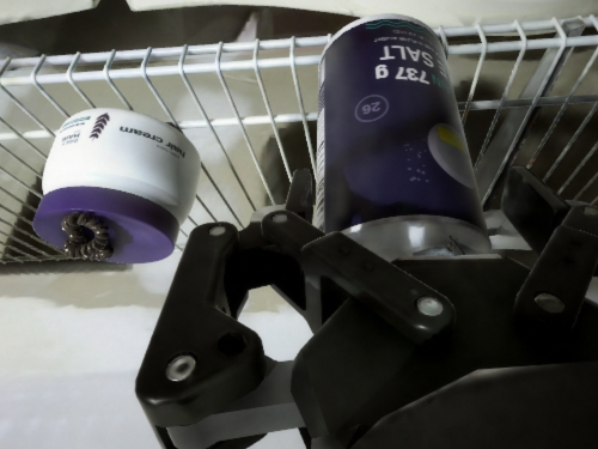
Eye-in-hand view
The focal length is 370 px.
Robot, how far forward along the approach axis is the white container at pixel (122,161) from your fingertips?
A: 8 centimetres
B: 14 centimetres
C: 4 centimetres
A
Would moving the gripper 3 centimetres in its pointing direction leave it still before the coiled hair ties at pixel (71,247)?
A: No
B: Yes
B
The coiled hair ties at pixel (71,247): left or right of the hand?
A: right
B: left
B
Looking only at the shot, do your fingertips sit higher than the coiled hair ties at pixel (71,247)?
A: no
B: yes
B
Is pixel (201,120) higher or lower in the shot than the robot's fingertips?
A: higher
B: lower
A
